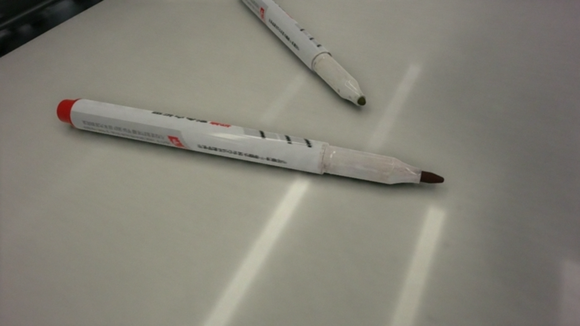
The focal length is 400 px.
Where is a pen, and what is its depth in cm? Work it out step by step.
Pixel: (154, 128)
Endpoints: (57, 108), (444, 180)
Size in the image = √((444 − 57)² + (180 − 108)²) = 394 px
Real size ≈ 13.3 cm
Distance from the camera = focal length × real size / size in the image = 400 × 13.3 / 394 = 13.5 cm
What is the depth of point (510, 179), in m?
0.122
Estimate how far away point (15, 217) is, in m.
0.123
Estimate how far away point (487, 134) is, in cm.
13.6
